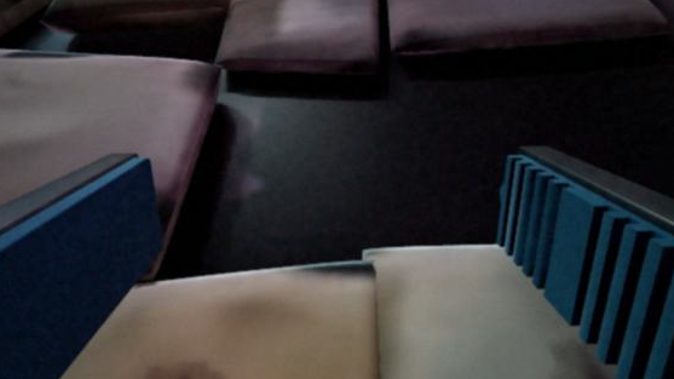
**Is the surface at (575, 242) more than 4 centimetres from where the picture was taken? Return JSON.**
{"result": true}

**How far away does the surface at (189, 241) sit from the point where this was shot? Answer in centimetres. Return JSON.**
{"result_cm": 12.4}

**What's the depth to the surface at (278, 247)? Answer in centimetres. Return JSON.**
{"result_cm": 12.2}

